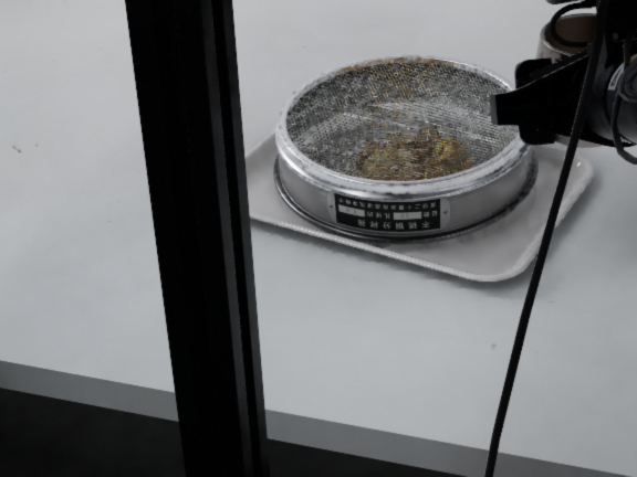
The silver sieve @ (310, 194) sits 38.9 inches from the camera.
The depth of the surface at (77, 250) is 39.0 inches.
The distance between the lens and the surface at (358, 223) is 38.3 inches.
